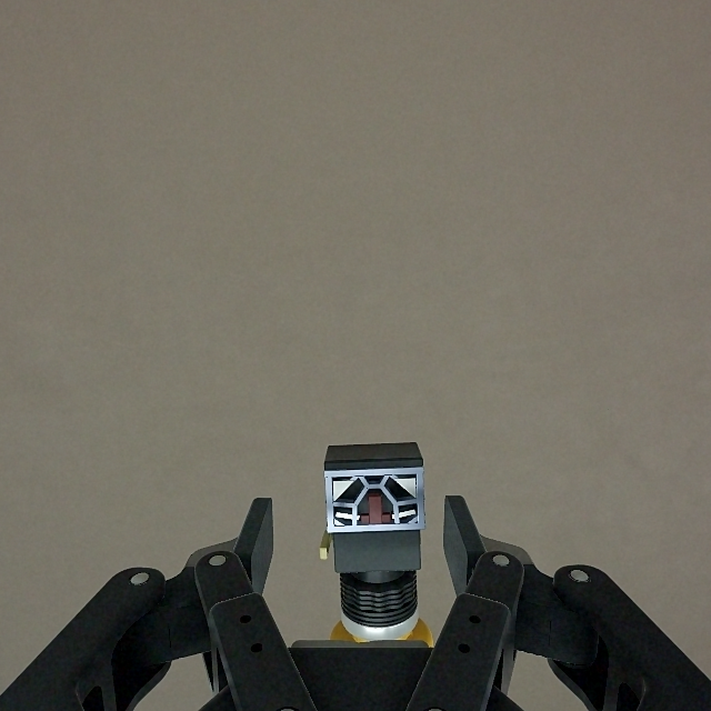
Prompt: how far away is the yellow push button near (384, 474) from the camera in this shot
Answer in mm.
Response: 185 mm

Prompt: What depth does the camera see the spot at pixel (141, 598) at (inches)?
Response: 5.0 in

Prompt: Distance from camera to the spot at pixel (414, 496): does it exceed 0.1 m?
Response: yes

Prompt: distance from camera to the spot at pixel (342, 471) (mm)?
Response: 185 mm

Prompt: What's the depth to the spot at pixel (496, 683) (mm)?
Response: 117 mm

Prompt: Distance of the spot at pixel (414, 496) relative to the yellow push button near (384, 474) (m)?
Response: 0.013 m

